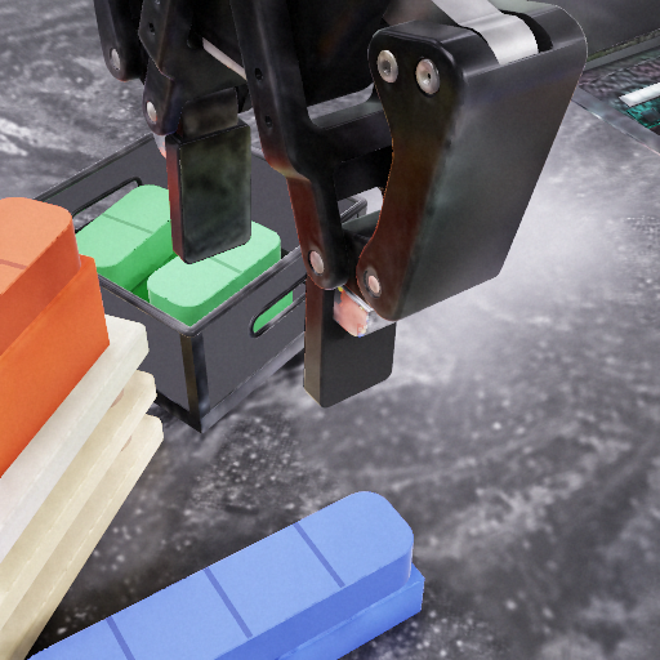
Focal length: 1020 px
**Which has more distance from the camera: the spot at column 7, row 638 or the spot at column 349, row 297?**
spot at column 7, row 638

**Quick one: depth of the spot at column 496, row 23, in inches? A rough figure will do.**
6

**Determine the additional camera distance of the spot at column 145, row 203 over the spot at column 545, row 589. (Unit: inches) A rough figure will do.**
4

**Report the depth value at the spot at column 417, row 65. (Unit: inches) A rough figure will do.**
6

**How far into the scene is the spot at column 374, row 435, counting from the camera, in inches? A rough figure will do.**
16

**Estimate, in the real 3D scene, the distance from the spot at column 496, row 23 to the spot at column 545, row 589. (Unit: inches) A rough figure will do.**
9

